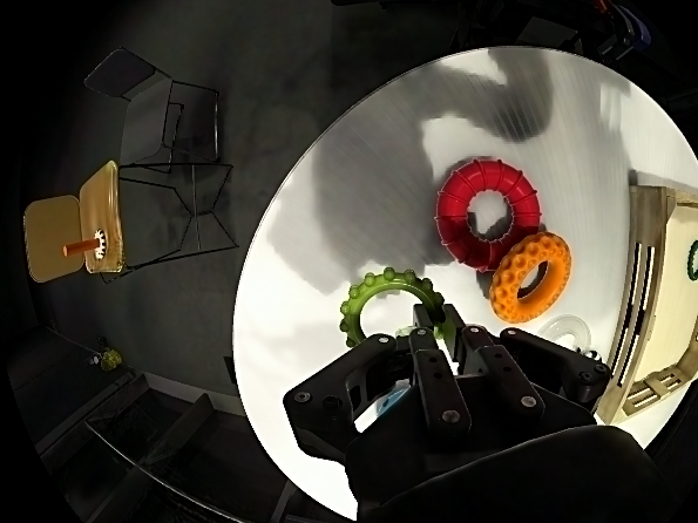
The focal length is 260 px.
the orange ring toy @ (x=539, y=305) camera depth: 20 centimeters
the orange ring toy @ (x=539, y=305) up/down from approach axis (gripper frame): Down: 1 centimeter
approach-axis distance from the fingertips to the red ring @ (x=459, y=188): 4 centimeters
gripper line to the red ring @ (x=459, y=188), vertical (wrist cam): Up: 8 centimeters
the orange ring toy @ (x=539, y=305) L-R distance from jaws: Right: 11 centimeters
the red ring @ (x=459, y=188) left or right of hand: Right
